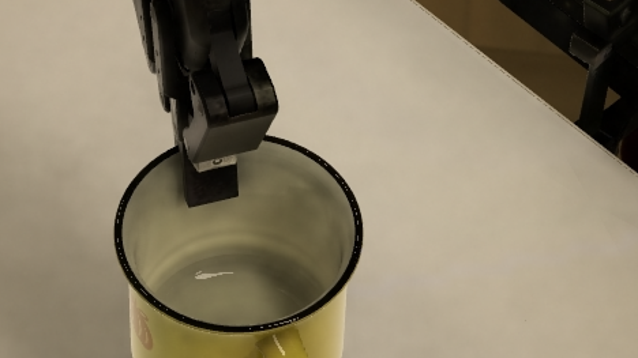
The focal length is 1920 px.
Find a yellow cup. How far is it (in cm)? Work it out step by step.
Pixel: (269, 351)
Edge pixels: (120, 266), (344, 309)
Size in pixels = √((344 - 120)² + (309 - 266)²) = 228 px
Real size ≈ 9.2 cm
Depth = focal length · real size / size in pixels = 1920 · 9.2 / 228 = 77.5 cm
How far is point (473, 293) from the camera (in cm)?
89.3
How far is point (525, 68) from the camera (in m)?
1.950
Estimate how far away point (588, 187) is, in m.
0.936
